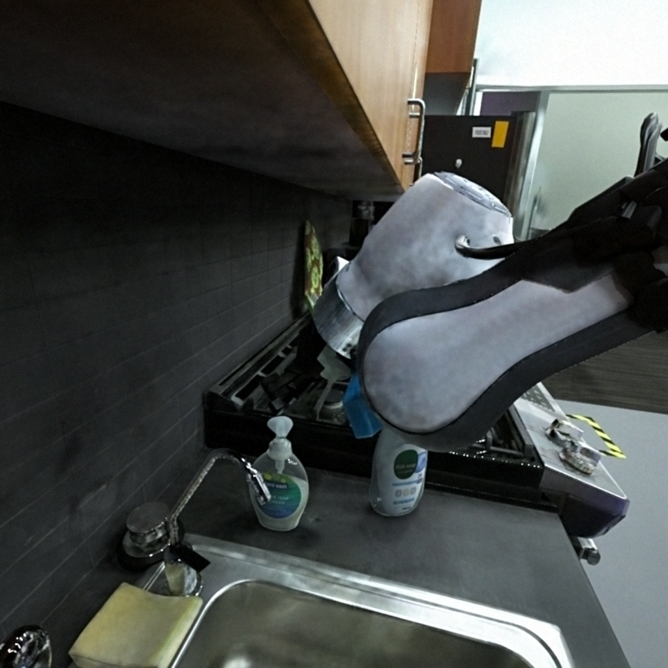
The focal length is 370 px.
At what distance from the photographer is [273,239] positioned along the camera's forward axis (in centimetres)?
92.4

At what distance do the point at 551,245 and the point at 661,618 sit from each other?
6.159ft

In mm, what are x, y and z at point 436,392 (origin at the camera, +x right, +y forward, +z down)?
(54, 195, 31)

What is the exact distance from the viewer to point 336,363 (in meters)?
0.365

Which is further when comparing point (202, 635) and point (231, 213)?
point (231, 213)

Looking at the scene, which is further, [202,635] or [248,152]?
[248,152]

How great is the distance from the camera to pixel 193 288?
0.605 m

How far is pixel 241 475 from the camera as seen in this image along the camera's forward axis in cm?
63.3

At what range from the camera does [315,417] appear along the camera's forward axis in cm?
64.6

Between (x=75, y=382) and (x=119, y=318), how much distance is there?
3.60 inches

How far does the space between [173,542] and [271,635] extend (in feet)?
0.637

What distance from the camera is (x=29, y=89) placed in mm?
265

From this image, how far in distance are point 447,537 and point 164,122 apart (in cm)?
61.9

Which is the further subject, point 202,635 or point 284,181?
point 284,181

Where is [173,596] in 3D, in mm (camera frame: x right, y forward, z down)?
(-180, 412, 294)

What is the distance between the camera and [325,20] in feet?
0.505

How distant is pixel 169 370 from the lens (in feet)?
1.865
